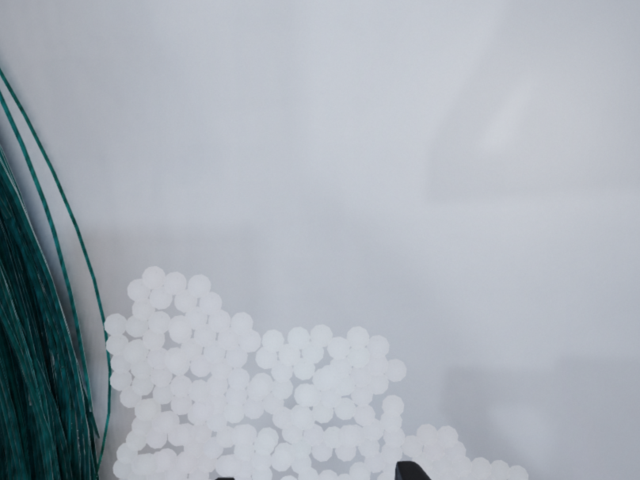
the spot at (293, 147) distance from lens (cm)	16
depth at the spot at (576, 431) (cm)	19
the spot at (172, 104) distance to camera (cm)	15
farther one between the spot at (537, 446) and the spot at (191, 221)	spot at (537, 446)
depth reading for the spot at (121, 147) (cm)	16
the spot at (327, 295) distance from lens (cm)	17
